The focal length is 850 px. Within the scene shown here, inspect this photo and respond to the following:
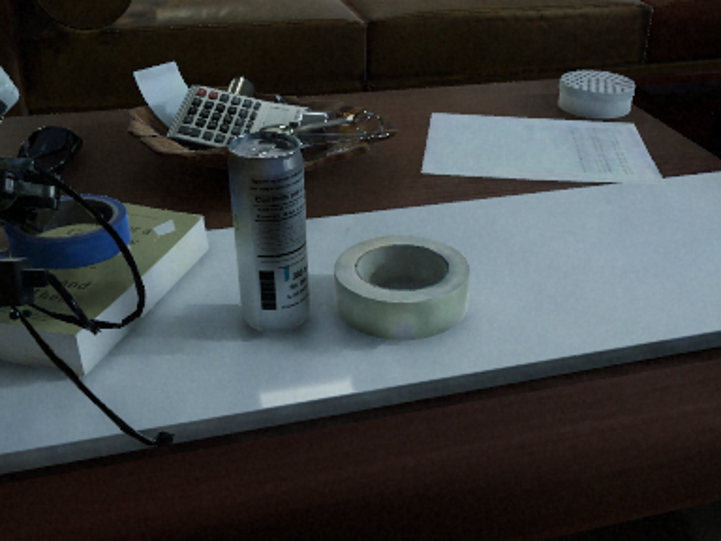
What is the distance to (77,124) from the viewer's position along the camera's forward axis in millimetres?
1127

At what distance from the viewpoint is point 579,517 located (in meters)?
0.752

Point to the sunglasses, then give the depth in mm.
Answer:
(42, 145), 1022 mm

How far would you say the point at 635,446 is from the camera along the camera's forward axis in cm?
72.4

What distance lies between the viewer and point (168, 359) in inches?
26.39

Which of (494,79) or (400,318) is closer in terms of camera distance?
(400,318)

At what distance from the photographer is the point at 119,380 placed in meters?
0.648

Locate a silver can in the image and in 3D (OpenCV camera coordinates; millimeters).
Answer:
(280, 216), at (-60, -41, 646)

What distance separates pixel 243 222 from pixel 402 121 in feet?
1.776

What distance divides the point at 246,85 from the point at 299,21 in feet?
2.061

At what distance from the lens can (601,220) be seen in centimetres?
87.5

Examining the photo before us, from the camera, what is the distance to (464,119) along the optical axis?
115.2cm

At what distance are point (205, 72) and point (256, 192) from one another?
107.7 cm

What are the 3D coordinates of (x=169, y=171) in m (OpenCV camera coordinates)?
(-0.220, -0.114, 0.994)

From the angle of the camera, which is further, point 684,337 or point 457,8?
point 457,8

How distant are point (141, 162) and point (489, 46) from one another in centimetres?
98.2

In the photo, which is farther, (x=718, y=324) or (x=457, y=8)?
(x=457, y=8)

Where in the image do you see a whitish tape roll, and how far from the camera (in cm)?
[393, 307], 67.3 cm

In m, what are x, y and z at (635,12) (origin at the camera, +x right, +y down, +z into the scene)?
(0.604, -0.568, 1.827)

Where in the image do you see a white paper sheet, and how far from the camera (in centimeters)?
(541,138), 109.1 centimeters

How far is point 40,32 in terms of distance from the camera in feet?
5.110

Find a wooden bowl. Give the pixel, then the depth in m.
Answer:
(147, 126), 0.984 m
